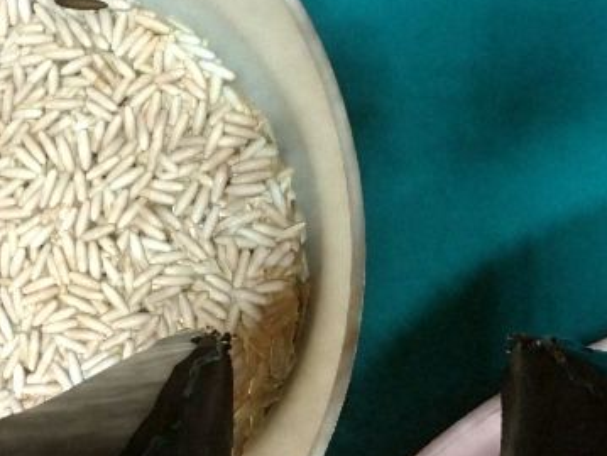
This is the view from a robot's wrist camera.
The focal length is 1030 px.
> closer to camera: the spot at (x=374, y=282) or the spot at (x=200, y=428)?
the spot at (x=200, y=428)
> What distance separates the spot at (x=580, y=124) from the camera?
160 millimetres
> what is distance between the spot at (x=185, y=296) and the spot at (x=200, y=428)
91 millimetres
